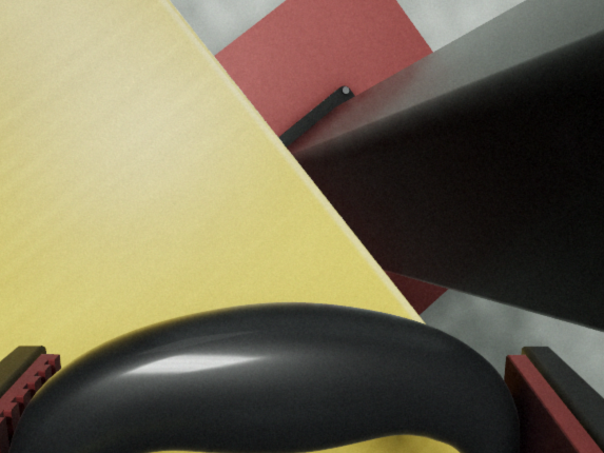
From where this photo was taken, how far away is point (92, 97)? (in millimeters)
about 171 millimeters

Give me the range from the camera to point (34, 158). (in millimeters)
about 168 millimeters

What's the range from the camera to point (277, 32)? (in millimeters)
about 892 millimeters

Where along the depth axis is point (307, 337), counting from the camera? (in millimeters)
about 90 millimeters

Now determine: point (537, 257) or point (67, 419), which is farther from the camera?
point (537, 257)

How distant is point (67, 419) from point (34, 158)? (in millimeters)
about 102 millimeters

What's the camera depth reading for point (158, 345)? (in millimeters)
about 87 millimeters

